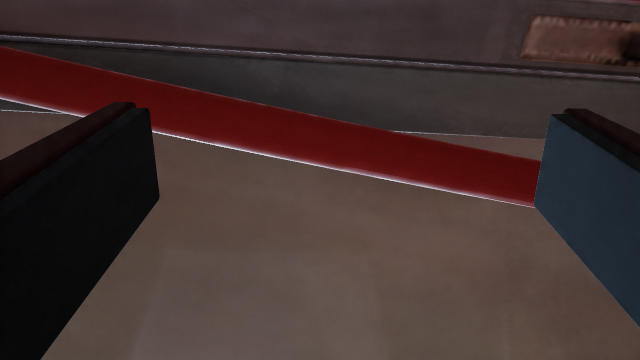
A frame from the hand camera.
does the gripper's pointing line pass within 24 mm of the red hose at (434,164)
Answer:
nope
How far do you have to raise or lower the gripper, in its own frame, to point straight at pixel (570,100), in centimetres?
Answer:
For the arm to point straight at pixel (570,100), its up/down shift in the gripper frame is 2.3 cm down.
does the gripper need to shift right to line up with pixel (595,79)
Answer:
yep
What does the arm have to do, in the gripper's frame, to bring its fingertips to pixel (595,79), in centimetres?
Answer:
Move the gripper 12.1 cm right, 1.3 cm down and 13.4 cm forward.
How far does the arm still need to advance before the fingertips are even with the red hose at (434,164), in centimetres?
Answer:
8.6 cm or so.
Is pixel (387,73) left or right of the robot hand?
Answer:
I'm going with right.
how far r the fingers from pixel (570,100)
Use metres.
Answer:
Estimated at 0.176 m.
